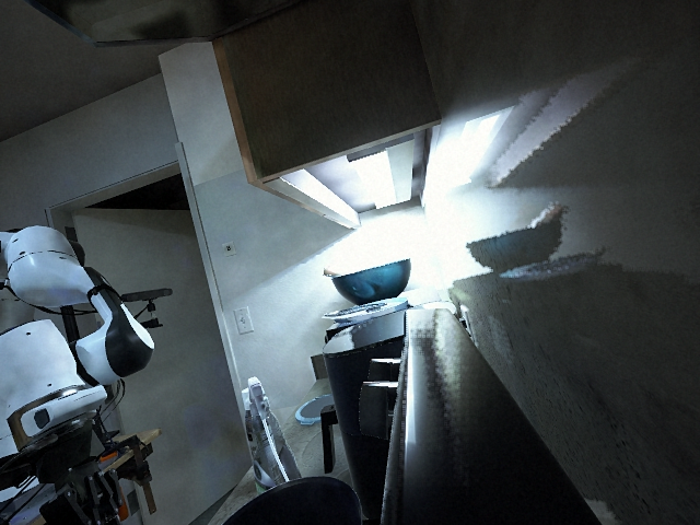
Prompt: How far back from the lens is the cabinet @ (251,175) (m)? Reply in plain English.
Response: Roughly 0.490 metres from the viewpoint.

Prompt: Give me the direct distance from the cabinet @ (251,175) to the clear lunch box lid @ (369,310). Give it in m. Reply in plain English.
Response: Best guess: 0.477 metres.

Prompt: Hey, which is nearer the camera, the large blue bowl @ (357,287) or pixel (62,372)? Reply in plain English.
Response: Pixel (62,372) is the nearer one.

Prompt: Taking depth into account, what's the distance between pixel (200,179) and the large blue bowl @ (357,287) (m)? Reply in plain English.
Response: That's roughly 0.962 metres.

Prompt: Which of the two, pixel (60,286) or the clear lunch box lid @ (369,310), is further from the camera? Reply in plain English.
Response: The clear lunch box lid @ (369,310), it's more distant.

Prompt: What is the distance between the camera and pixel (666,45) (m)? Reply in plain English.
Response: 0.091 metres.

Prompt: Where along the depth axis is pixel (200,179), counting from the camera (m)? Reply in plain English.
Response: I'd say 1.467 metres.

